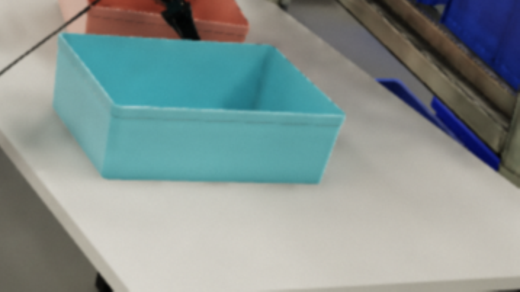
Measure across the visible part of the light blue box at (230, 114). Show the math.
Actual size ≈ 37.8 cm
Endpoints: (52, 104), (344, 121)
Apparent size = √((344 - 52)² + (121 - 104)²) = 292 px
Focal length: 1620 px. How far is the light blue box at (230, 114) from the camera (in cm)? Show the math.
Depth = focal length × actual size / apparent size = 1620 × 37.8 / 292 = 209.7 cm
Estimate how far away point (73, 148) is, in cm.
203.2
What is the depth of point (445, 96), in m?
2.392
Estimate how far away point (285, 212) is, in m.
1.978
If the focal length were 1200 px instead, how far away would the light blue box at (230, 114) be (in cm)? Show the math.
Depth = focal length × actual size / apparent size = 1200 × 37.8 / 292 = 155.3 cm
